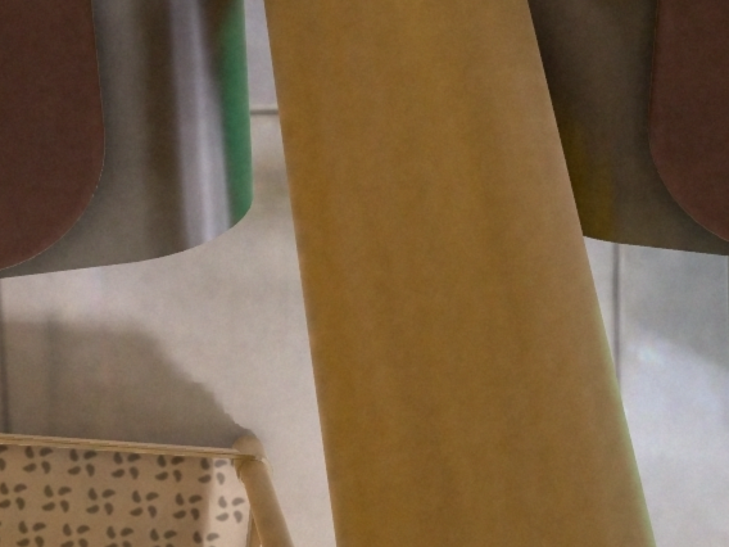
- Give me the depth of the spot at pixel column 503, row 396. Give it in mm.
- Looks like 75 mm.
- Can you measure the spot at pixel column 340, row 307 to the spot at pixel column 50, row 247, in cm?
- Roughly 2.6 cm.
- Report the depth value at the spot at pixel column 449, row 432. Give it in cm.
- I'd say 7.5 cm.
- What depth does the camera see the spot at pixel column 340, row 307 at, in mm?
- Around 81 mm.
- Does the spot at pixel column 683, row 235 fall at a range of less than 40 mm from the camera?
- No
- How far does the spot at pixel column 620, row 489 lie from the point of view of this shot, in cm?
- Depth: 7.6 cm.
